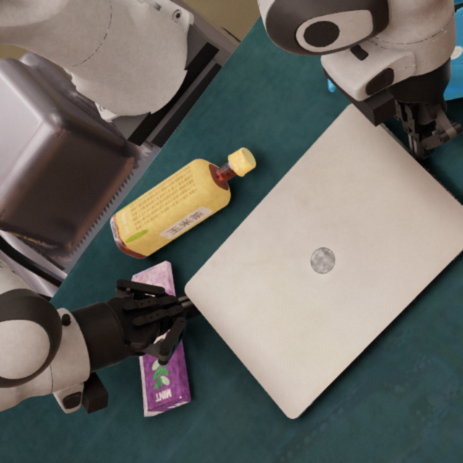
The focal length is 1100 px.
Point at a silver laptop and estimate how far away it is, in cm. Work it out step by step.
Location: (344, 224)
Opposite edges: (234, 352), (421, 162)
Size in the image = sqrt((421 - 234)^2 + (352 - 162)^2) = 267 px
True size ≈ 30.4 cm
Distance = focal length * true size / size in the image = 1100 * 30.4 / 267 = 125.2 cm
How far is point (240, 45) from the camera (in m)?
1.431
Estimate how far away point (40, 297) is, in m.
1.093
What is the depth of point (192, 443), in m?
1.311
